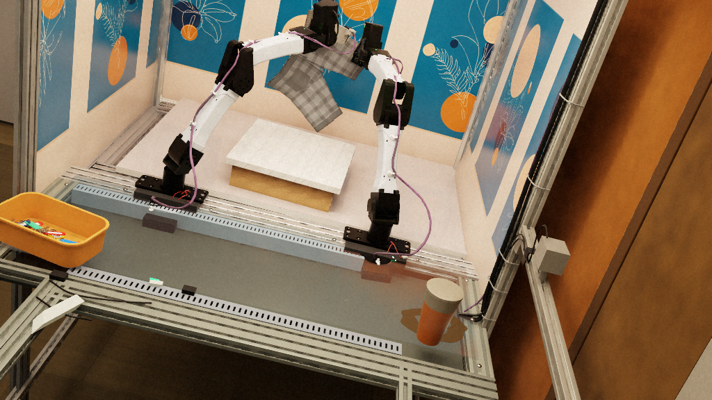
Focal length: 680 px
Checking: how far is the board near (281, 174) from my camera right now, in feet?
Answer: 6.8 feet
Can you tell how far the orange tray near (49, 242) is from the camera, in feet?
Answer: 5.0 feet
If you measured from the camera, how much farther would the point at (484, 295) be than the point at (633, 264), in feet?
Answer: 1.5 feet
